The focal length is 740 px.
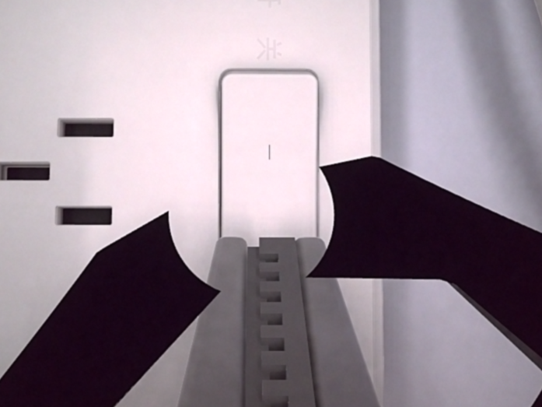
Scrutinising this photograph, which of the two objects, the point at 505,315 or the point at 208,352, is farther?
the point at 208,352

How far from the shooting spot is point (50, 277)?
10.5cm

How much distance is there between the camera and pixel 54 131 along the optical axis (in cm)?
10.7

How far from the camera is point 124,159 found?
0.11m

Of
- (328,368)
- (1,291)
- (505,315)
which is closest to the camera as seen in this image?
(505,315)

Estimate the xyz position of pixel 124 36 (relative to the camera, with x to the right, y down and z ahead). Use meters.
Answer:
(-0.022, -0.025, 0.108)

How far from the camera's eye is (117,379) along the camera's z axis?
0.02 m

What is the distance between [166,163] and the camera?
10.7cm

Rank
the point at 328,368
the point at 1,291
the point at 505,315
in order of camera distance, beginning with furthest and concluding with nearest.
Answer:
the point at 1,291
the point at 328,368
the point at 505,315

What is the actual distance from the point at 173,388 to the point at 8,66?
0.172ft

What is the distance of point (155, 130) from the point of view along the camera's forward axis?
10.7 centimetres

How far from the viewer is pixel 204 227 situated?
10.7cm

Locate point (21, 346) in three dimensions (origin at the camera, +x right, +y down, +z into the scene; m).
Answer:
(-0.035, 0.020, 0.104)

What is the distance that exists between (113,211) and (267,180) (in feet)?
0.07

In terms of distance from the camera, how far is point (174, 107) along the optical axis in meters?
0.11

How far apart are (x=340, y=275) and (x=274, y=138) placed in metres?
0.09

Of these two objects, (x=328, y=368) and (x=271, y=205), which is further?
(x=271, y=205)

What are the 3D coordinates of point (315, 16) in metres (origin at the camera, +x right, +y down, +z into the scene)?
(0.007, -0.028, 0.110)

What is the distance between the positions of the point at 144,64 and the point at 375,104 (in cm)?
3.4

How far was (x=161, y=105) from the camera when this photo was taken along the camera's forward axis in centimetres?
10.8

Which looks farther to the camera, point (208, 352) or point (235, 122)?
point (235, 122)
